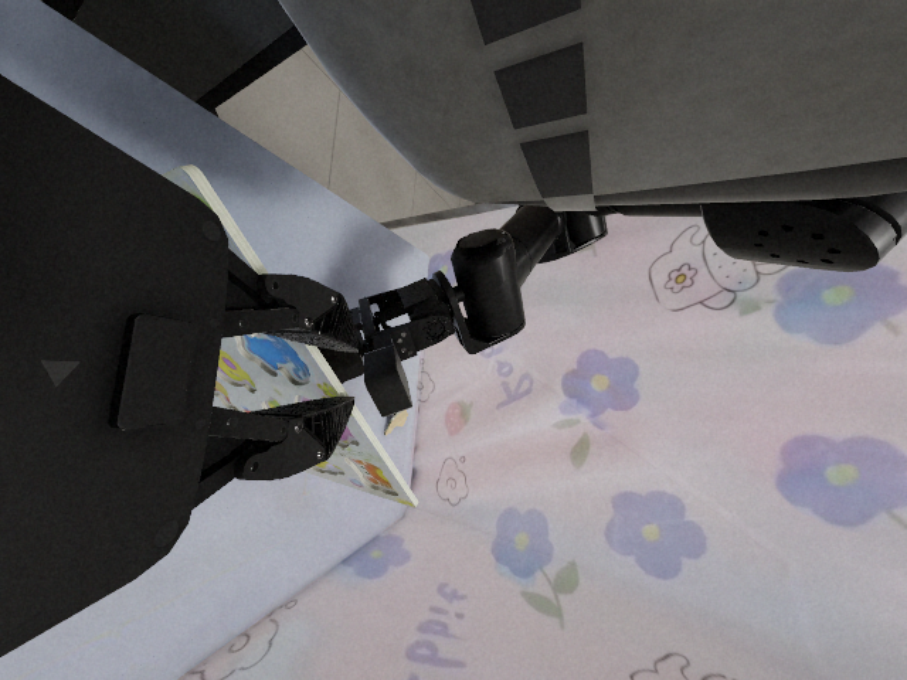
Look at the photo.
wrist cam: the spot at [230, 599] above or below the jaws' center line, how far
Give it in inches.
10.6 in down
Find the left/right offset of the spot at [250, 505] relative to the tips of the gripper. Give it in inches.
8.0 in to the left
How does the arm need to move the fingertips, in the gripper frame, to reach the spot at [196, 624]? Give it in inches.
9.0 in to the left, 10.8 in down, 5.1 in forward
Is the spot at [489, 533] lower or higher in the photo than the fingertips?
lower
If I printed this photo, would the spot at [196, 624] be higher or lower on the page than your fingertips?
lower
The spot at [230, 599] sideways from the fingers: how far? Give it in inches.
8.5 in to the left
